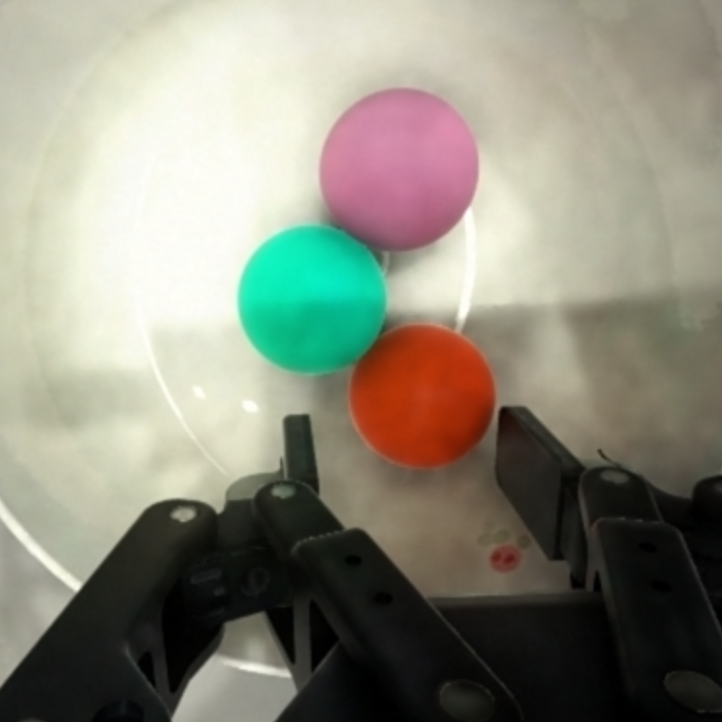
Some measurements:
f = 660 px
The green ball seen at (327, 288) has a depth from the camera of 15.7cm.
The breadth of the green ball seen at (327, 288) is about 3.8cm.
Measured from the camera, the purple ball seen at (386, 185) is 14.8cm away.
Width-wise, the orange red ball seen at (399, 413) comes in at 3.8cm.
The purple ball seen at (386, 185) has a width of 3.7cm.
